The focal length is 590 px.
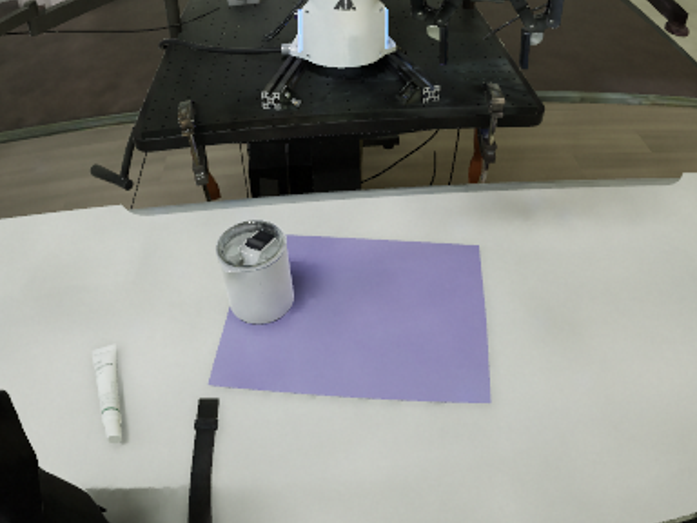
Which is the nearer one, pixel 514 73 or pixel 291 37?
pixel 514 73

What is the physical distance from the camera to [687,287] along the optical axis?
2.478 feet

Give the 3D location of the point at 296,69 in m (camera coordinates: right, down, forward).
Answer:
(-0.092, -0.322, 0.961)

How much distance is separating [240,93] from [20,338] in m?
0.524

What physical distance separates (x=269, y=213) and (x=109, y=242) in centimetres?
25.3

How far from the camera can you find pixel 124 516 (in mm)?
560

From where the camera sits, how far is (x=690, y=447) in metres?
0.580

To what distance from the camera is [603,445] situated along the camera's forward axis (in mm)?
595

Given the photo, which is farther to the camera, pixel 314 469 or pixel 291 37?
pixel 291 37

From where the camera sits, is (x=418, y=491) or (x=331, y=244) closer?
(x=418, y=491)

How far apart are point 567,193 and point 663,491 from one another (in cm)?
51.5

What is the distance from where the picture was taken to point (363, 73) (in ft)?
3.283

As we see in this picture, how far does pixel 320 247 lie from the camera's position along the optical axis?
82.9 centimetres

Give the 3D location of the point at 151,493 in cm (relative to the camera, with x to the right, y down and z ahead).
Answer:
(-21.7, 24.5, 58.0)

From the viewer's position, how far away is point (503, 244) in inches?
32.61

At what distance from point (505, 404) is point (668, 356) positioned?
23.8 cm

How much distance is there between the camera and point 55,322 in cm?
75.1
